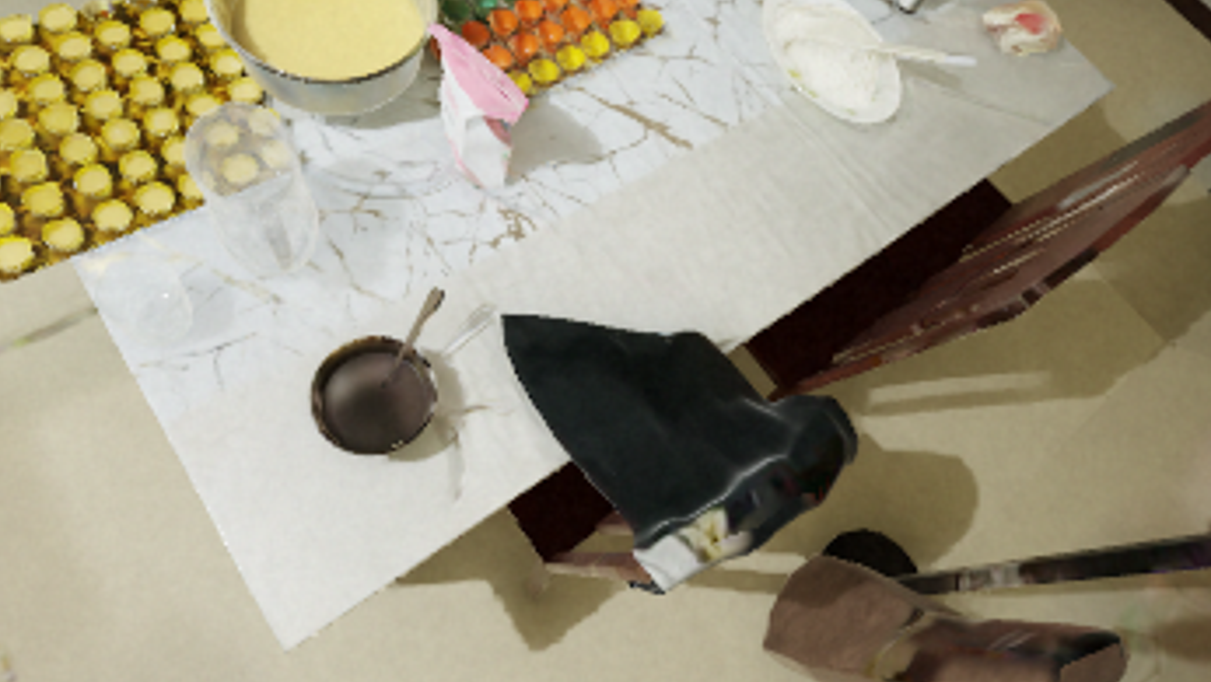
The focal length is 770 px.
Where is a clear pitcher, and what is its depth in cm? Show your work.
Location: (225, 138)
Edge pixels: (221, 105), (291, 272)
Apparent size = √((291 - 221)² + (272 - 105)²) = 181 px
True size ≈ 19.2 cm
Distance from the camera = focal length × true size / apparent size = 770 × 19.2 / 181 = 81.7 cm
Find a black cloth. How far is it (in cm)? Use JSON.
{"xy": [659, 400], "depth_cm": 97.9}
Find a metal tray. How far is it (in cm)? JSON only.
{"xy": [110, 166], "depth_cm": 96.0}
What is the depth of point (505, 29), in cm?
115.5
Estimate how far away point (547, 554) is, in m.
1.23
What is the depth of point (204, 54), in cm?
105.7
